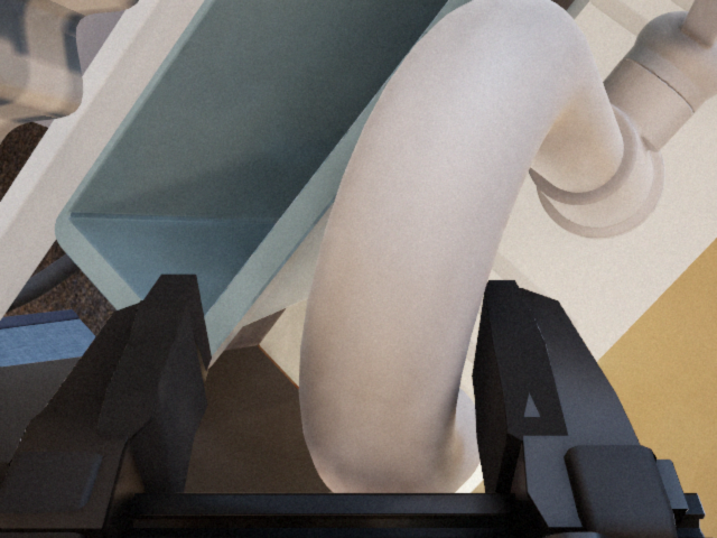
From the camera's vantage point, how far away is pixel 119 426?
10.4 centimetres

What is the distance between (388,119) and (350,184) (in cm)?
1.1

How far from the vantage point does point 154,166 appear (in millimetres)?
205

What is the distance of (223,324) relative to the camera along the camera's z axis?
6.91 inches

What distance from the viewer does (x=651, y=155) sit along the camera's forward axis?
0.987 feet

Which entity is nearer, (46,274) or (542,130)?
(542,130)

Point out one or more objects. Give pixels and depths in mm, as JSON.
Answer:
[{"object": "tap spout", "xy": [519, 80], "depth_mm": 117}]

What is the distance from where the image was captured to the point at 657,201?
30.1 cm

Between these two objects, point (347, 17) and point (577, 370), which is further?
point (347, 17)

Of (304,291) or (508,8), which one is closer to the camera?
(508,8)

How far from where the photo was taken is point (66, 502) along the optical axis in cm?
9.5

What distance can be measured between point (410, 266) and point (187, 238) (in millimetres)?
131

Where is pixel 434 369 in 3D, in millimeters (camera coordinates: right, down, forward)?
(11, 15, 115)

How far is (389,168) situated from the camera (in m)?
0.111

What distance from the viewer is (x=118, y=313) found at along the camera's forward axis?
0.410 ft

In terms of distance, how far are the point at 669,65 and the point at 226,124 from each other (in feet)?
0.477

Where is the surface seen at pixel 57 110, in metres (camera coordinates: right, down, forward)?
(-0.055, -0.029, 0.141)

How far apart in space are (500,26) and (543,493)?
0.232 feet
